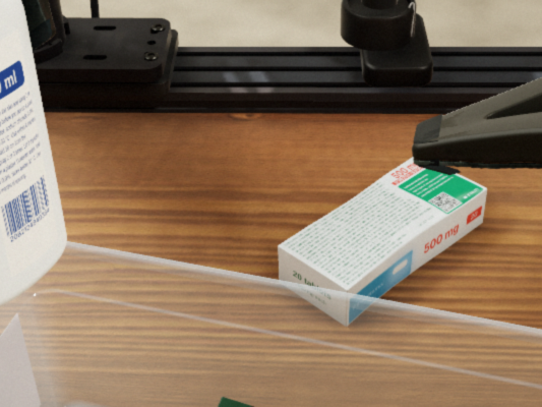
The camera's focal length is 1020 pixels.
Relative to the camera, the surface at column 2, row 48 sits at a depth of 31.5 centimeters.
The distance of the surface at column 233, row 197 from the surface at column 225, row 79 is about 11.1 centimeters.
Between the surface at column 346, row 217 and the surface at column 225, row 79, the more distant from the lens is the surface at column 225, row 79.
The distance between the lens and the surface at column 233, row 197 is 61.6 centimeters.
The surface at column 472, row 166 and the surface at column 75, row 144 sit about 48.9 centimeters from each other.
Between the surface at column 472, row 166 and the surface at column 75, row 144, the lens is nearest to the surface at column 472, row 166.
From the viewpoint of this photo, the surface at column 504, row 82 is 68.3 centimeters away.
